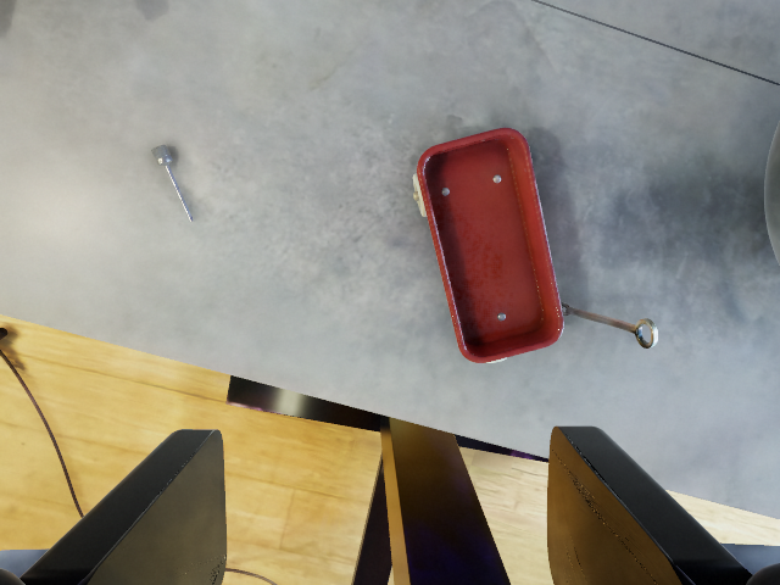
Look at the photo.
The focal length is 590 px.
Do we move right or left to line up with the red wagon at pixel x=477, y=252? Right.
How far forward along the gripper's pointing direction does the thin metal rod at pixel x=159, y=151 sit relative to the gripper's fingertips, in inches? 8.0in.
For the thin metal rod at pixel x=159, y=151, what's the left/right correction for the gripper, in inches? Left by 4.3in.
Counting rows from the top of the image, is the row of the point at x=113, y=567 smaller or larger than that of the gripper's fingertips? Larger.
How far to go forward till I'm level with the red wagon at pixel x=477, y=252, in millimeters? 198mm.
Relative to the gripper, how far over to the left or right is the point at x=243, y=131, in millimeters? Left by 71mm.
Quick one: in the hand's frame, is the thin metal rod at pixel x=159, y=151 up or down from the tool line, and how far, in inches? Up by 3.0in.
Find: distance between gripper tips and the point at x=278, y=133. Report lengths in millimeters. 237mm.
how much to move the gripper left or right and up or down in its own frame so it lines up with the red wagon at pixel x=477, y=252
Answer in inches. Right by 1.6in, up by 1.1in.
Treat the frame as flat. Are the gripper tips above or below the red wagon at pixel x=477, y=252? Below.
